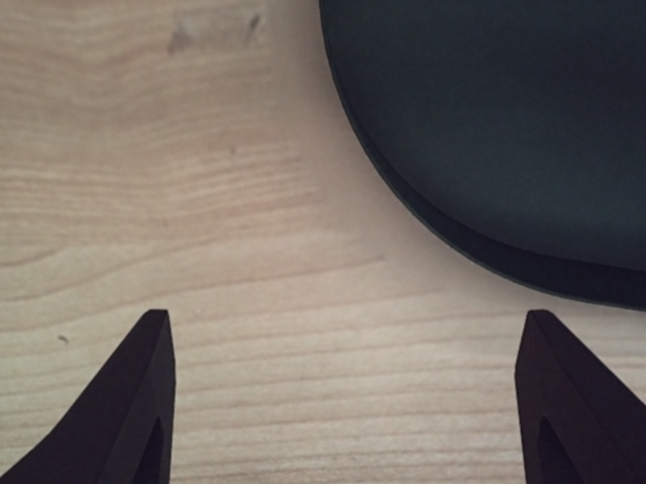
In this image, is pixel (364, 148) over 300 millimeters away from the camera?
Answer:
no
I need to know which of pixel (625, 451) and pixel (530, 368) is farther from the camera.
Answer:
pixel (530, 368)
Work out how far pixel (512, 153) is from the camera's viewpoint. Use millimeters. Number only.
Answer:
238
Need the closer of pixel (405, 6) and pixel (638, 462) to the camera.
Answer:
pixel (638, 462)
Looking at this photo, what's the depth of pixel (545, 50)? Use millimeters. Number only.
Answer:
231
